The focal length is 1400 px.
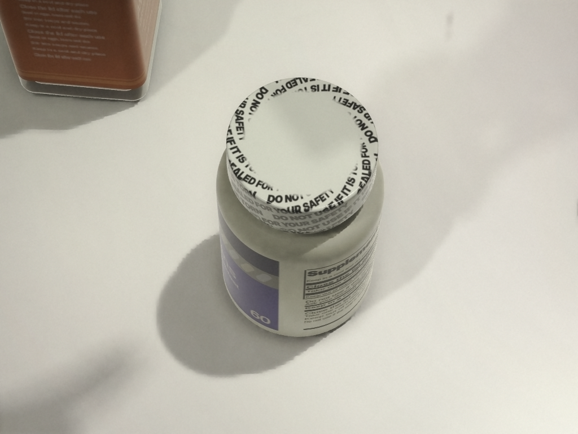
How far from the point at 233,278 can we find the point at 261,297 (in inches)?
0.45

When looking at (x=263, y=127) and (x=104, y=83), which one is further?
(x=104, y=83)

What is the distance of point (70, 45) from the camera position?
433 millimetres

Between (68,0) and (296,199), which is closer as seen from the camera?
(296,199)

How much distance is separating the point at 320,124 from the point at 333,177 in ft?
0.052

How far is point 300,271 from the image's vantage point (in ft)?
1.249

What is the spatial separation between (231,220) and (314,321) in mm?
55

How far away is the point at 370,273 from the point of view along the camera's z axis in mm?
421

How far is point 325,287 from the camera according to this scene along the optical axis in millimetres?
394

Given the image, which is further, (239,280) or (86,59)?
(86,59)

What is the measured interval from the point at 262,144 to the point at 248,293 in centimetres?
6.2

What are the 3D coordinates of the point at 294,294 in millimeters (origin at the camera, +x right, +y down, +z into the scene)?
(2, 22, 396)

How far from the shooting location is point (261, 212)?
36.2cm

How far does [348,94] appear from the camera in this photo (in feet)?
1.213

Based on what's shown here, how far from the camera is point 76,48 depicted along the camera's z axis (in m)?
0.435

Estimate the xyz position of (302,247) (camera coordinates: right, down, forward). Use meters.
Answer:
(0.004, 0.008, 0.371)

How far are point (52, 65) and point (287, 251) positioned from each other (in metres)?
0.119

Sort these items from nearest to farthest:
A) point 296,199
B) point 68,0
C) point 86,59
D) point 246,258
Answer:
point 296,199, point 246,258, point 68,0, point 86,59

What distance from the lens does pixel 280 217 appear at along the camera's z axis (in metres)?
0.360

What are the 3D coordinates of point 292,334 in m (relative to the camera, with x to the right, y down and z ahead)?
(0.001, 0.035, 0.425)

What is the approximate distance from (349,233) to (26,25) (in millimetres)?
125

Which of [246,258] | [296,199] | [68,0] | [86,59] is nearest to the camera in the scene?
[296,199]

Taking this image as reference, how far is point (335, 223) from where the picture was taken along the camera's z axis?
0.365 meters
